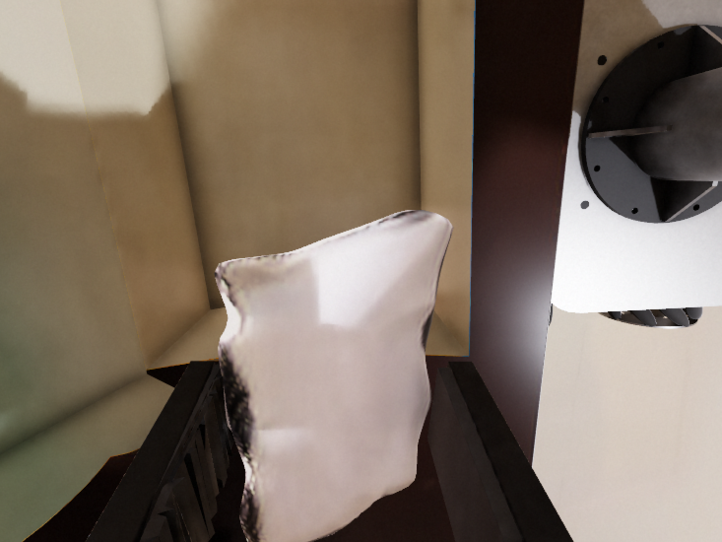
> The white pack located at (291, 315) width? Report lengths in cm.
Roughly 5.6cm
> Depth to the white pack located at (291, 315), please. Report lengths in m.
Roughly 0.091m
